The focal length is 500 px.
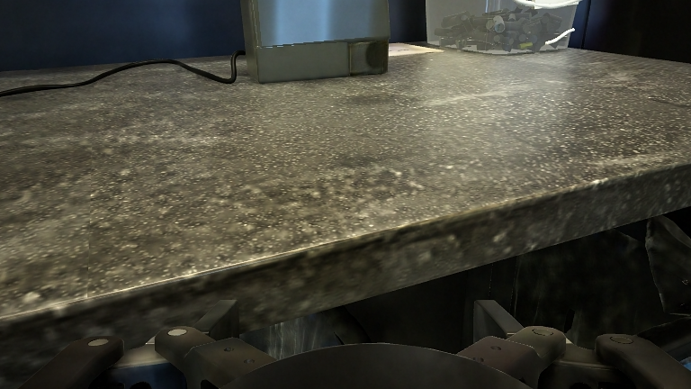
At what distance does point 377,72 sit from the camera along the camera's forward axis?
0.592 meters

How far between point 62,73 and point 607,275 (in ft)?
2.520

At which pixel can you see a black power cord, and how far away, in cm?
[193,70], 60.7 cm

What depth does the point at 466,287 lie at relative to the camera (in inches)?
12.37

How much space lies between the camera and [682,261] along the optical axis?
0.562 meters

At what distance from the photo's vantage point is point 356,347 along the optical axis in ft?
0.200

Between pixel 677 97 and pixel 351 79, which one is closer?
pixel 677 97

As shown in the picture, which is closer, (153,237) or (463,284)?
(153,237)

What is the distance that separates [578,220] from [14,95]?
0.539 metres

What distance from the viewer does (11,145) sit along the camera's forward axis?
35.6cm

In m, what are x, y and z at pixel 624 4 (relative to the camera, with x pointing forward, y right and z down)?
(1.086, 0.605, -0.412)

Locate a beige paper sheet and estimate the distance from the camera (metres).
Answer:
(406,48), 0.808 metres

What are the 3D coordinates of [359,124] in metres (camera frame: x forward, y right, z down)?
(0.393, 0.011, -0.055)

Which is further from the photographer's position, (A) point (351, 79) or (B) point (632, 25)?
(B) point (632, 25)

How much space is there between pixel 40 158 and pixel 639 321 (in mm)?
675

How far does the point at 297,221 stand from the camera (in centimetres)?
23.6

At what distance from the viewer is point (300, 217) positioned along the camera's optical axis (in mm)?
240

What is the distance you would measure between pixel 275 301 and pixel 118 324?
0.062 meters

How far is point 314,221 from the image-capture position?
235 millimetres
